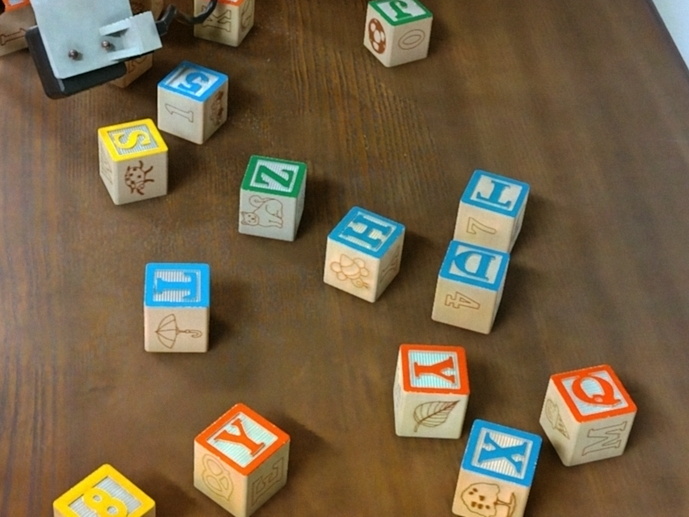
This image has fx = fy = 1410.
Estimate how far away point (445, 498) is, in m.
0.62
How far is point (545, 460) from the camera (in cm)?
63.6
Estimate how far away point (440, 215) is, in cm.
76.2
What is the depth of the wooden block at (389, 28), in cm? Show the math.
Real span ≈ 4.0 cm
Edge pixels: (365, 26), (430, 33)
Apparent span = √((430 − 365)² + (33 − 26)²) = 65 px
Depth = focal length × real span ÷ apparent span = 1410 × 4.0 ÷ 65 = 86.8 cm
